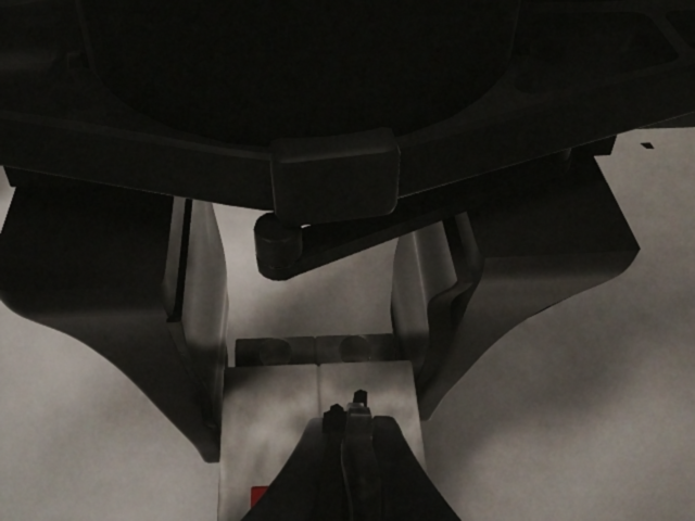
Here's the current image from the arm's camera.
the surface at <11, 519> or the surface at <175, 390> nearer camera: the surface at <175, 390>
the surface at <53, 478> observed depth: 19 centimeters
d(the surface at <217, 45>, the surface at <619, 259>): 6 centimeters
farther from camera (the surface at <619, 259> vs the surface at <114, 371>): the surface at <114, 371>
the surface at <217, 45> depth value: 8 centimeters
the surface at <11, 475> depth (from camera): 19 centimeters
